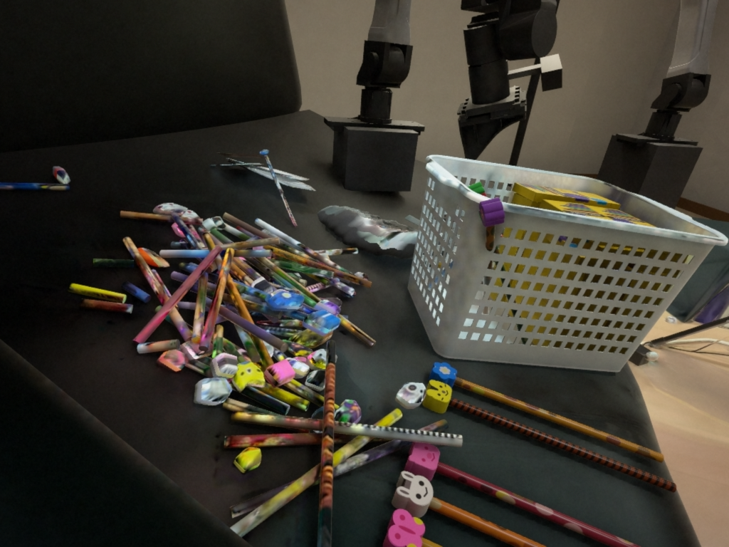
the white basket at (455,310) distance from lens (centimeters) = 36.9
measured depth of the wine red pencil at (422,466) (centimeters) = 26.6
proximity winner the brown pencil at (440,397) vs the spot at (332,457) = spot at (332,457)
